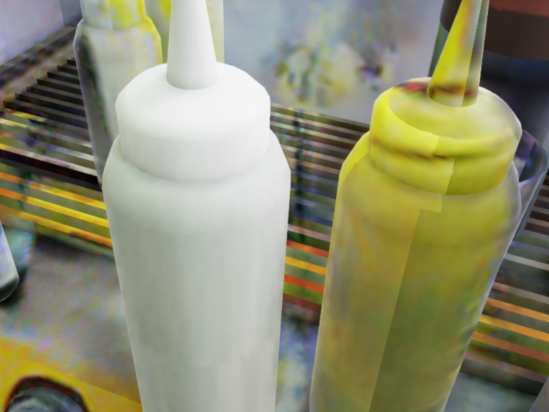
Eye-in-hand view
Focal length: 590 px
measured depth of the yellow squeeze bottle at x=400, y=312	21 centimeters.
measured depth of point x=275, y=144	20 centimeters.
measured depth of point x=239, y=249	19 centimeters.
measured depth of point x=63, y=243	40 centimeters.
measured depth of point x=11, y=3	66 centimeters.
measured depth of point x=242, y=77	19 centimeters.
